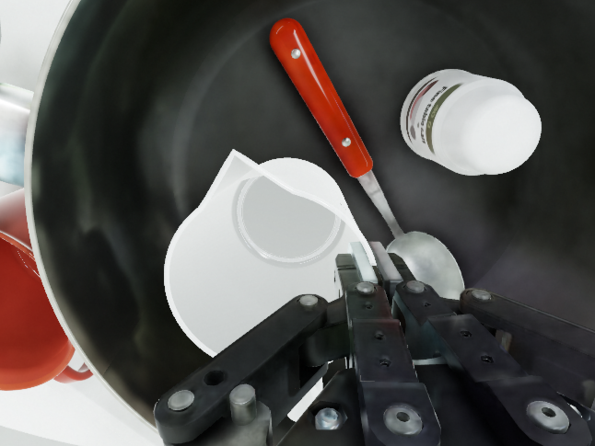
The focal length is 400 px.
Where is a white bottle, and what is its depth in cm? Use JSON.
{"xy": [500, 132], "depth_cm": 14.7}
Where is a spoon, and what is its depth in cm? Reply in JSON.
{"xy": [440, 262], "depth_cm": 23.8}
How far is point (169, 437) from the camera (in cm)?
8.0
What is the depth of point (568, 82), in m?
0.189
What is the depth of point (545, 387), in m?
0.076
